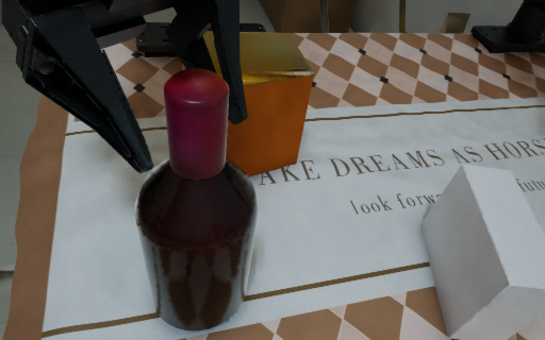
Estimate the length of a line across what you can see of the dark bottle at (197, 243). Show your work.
Physical span: about 7.1 cm
Opposite edges: (140, 246), (253, 242)
Span in pixels = sqrt((253 - 140)^2 + (246 - 242)^2) = 113 px
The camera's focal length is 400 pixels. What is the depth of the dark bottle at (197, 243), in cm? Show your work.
Distance = focal length * physical span / span in pixels = 400 * 7.1 / 113 = 25.1 cm
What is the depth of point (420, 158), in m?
0.507
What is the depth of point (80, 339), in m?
0.300
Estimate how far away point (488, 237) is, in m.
0.308
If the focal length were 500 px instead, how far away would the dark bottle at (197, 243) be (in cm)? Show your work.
Distance = focal length * physical span / span in pixels = 500 * 7.1 / 113 = 31.4 cm
